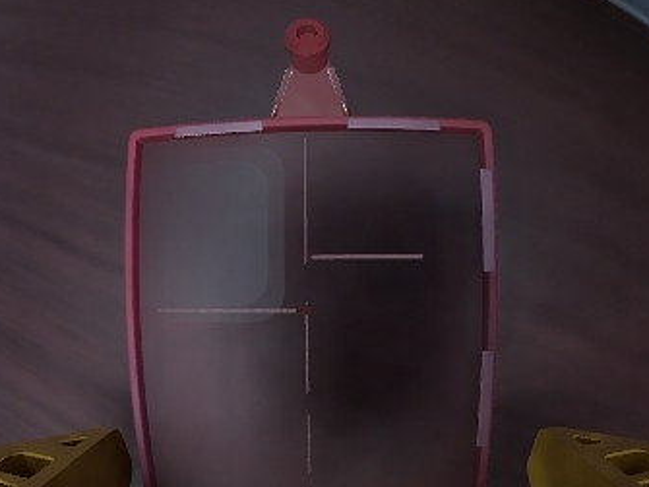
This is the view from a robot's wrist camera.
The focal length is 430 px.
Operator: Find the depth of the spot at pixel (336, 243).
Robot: 8.1 centimeters.
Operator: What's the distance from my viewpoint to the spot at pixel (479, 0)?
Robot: 12.8 centimeters.
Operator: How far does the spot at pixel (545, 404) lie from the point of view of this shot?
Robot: 11.9 centimeters.
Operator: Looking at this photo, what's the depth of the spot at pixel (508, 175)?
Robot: 12.4 centimeters.
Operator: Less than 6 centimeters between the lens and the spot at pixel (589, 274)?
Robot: No.
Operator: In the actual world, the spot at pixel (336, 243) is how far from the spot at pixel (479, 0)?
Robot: 11.0 centimeters.
